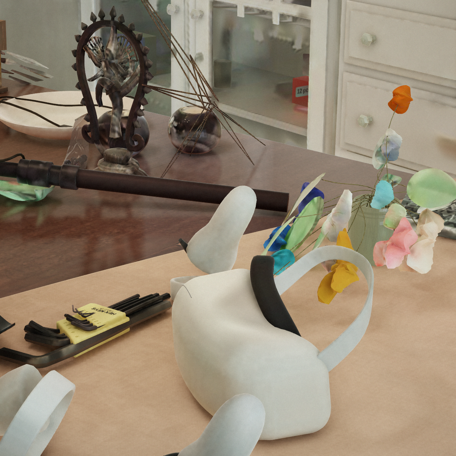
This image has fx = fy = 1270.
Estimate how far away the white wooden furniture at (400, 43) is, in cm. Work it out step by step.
Actual span ≈ 15.2 cm
Edge pixels: (395, 74), (407, 11)
Span in pixels = sqrt((407 - 395)^2 + (74 - 11)^2) = 64 px
Distance = focal length * actual span / span in pixels = 1270 * 15.2 / 64 = 301.6 cm
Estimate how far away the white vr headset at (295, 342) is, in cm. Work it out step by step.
Actual span ≈ 16.1 cm
Edge pixels: (176, 359), (364, 333)
Span in pixels = sqrt((364 - 176)^2 + (359 - 333)^2) = 190 px
Distance = focal length * actual span / span in pixels = 1270 * 16.1 / 190 = 107.6 cm
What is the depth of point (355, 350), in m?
1.177
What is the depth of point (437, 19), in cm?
285.2
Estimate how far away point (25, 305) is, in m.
1.266
